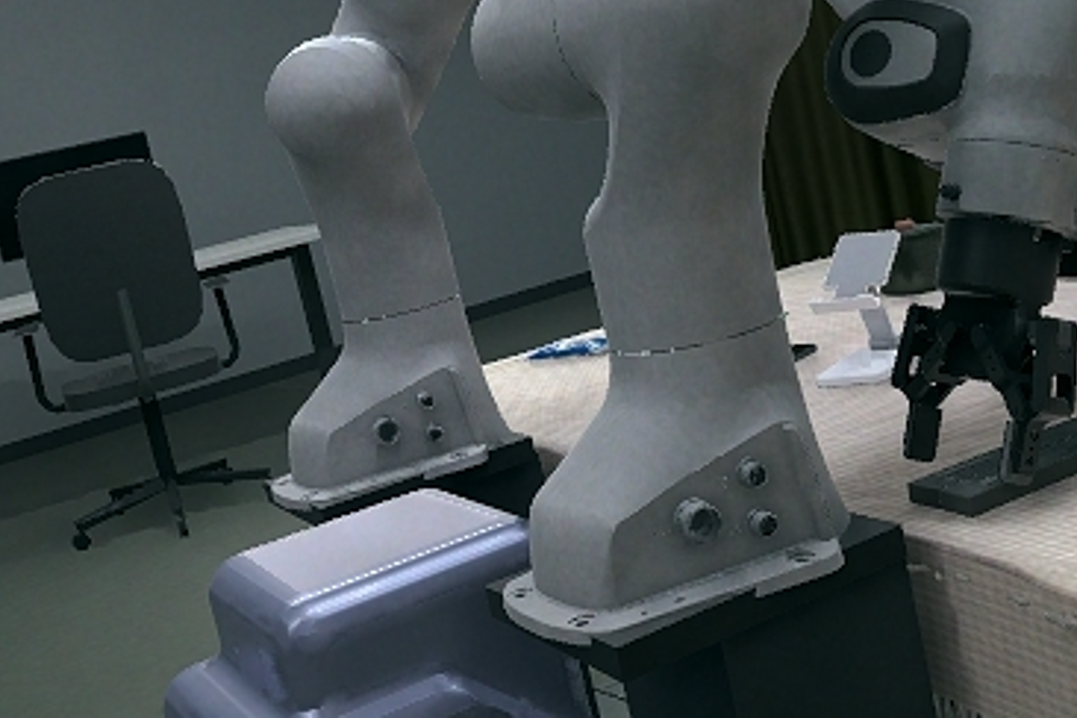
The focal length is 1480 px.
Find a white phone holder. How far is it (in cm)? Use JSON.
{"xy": [872, 269], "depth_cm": 134.7}
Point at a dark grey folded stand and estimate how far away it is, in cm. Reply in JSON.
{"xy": [978, 478], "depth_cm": 94.5}
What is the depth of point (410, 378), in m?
1.298
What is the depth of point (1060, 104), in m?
0.923
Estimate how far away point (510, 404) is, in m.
1.576
